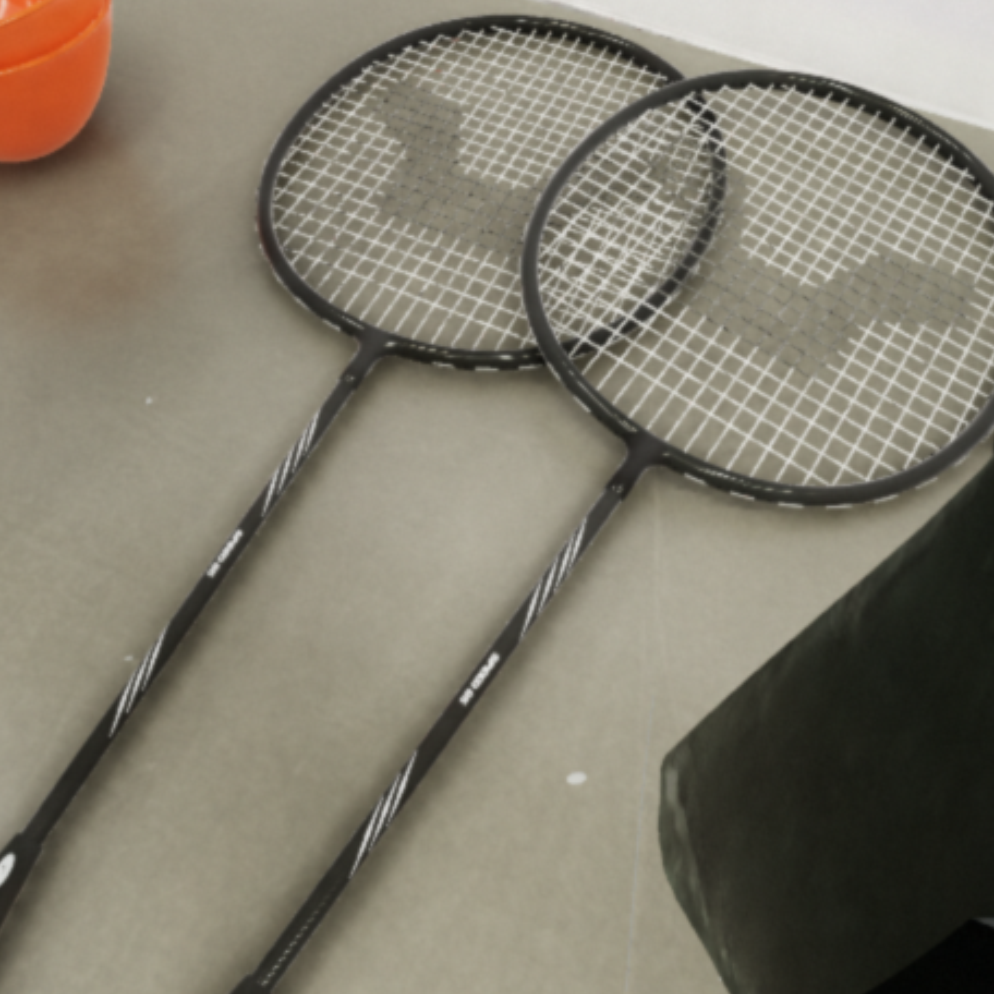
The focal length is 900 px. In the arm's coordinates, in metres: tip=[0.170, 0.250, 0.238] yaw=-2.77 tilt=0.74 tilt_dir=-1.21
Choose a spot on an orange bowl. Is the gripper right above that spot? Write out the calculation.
Orange bowl: at (73, 83)
Going straight down, the gripper lands at: (342, 941)
Error right in the picture ≈ -0.121 m
Error up in the picture ≈ 0.329 m
Picture right, in the arm's axes = (cos(yaw), sin(yaw)) = (cos(-2.77), sin(-2.77)) = (-0.932, -0.363)
Picture up, in the arm's axes = (-sin(yaw), cos(yaw)) = (0.363, -0.932)
Move = error right × picture right + error up × picture up = -0.121 × (-0.932, -0.363) + 0.329 × (0.363, -0.932) = (0.232, -0.263) m
New position = tip + move = (0.170, 0.250) + (0.232, -0.263) = (0.402, -0.013) m
Distance to move = √(0.232² + (-0.263)²) = 0.351 m
Lined up (within 0.02 m)? 0.351 ≥ 0.02, so no
